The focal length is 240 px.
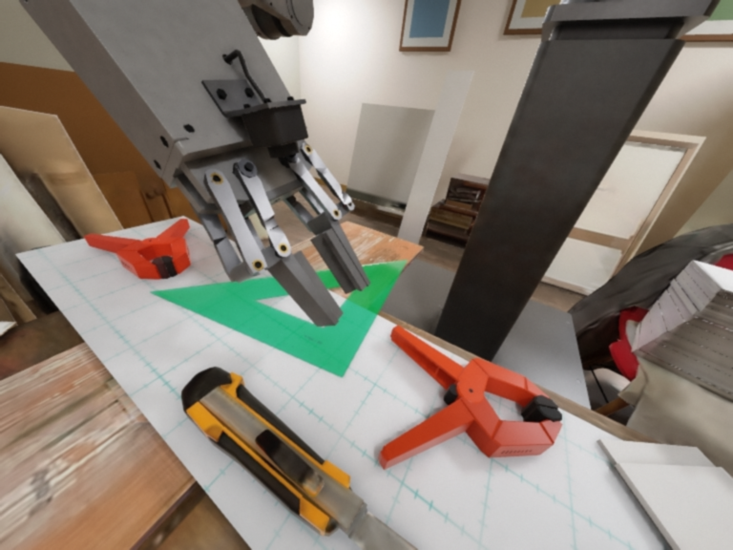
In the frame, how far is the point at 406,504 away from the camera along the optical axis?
150mm

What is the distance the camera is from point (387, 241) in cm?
47.5

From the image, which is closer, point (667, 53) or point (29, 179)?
point (667, 53)

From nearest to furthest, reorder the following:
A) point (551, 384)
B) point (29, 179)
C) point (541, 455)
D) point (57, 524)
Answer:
1. point (57, 524)
2. point (541, 455)
3. point (551, 384)
4. point (29, 179)

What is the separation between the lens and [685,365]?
0.60 meters

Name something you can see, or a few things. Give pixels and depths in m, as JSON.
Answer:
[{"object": "green set square", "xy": [264, 327], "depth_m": 0.252}, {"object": "white strip", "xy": [615, 449], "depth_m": 0.187}]

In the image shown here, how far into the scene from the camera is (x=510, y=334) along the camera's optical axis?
690mm

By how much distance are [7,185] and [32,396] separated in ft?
3.79

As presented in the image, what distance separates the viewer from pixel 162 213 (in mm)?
1534

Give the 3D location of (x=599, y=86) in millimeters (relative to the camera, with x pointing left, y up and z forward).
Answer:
(-285, 230, 296)

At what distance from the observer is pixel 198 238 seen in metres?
0.39

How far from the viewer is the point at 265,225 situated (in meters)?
0.14

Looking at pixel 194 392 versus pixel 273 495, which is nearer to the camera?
pixel 273 495

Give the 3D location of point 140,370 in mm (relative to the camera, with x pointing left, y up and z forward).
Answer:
(188, -79, 202)

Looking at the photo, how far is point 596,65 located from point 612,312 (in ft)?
2.80

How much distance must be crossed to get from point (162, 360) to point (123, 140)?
1.71 m

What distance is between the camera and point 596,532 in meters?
0.15

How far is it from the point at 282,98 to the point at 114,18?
7.8cm
